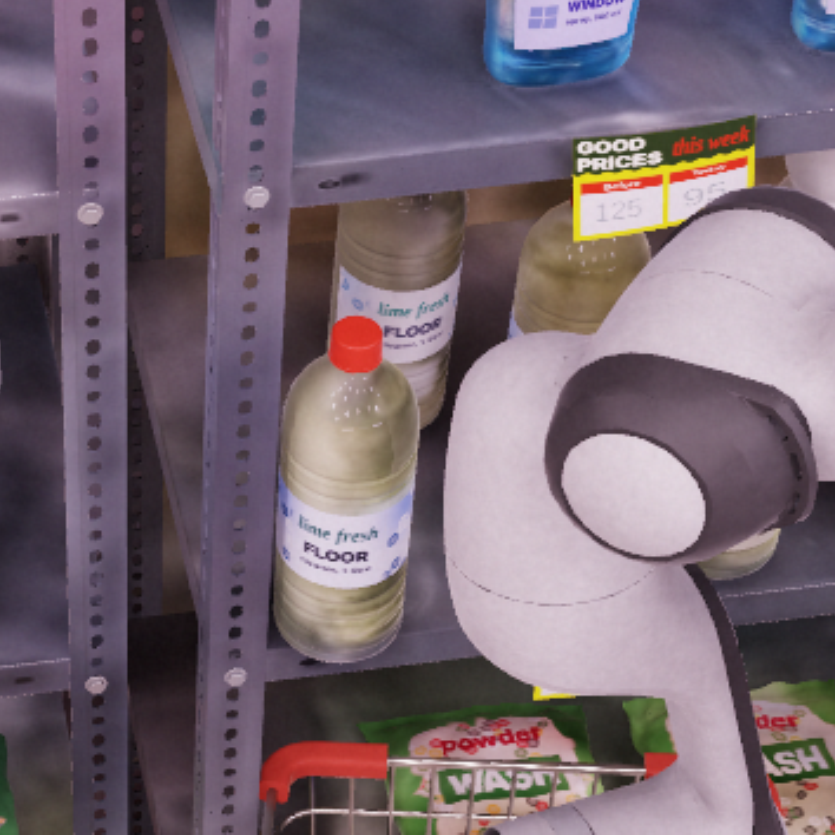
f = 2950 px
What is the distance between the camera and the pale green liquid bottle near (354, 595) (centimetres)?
~177 cm
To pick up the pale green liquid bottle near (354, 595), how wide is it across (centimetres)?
~8 cm
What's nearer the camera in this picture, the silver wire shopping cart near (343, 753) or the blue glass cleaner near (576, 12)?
The blue glass cleaner
